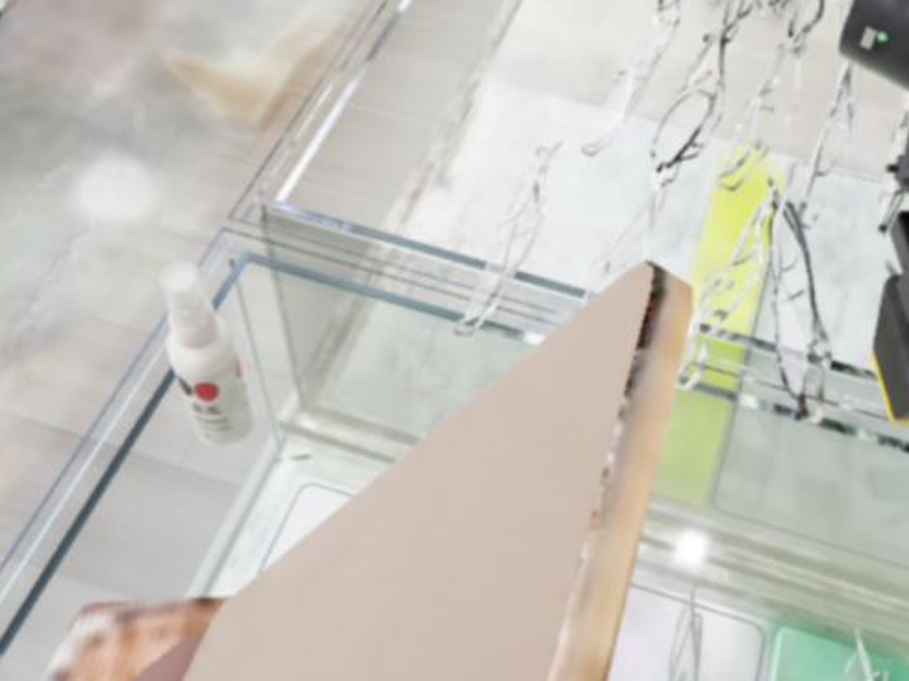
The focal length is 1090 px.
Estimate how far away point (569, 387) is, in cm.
25.1
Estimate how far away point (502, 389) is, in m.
0.292
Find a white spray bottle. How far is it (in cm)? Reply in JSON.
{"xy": [206, 382], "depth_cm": 48.0}
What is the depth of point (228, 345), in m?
0.478
